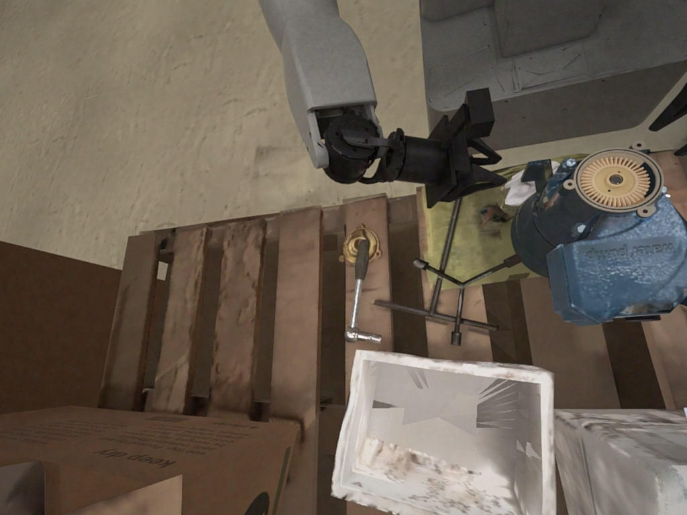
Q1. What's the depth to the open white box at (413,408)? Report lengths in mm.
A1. 474

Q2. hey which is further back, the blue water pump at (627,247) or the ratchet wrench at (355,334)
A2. ratchet wrench

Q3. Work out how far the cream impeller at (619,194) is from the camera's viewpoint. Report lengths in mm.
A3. 319

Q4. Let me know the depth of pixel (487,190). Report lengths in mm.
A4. 542

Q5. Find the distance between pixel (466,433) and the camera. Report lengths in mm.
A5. 442

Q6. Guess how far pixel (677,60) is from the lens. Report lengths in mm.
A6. 541

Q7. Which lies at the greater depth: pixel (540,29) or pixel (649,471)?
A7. pixel (540,29)

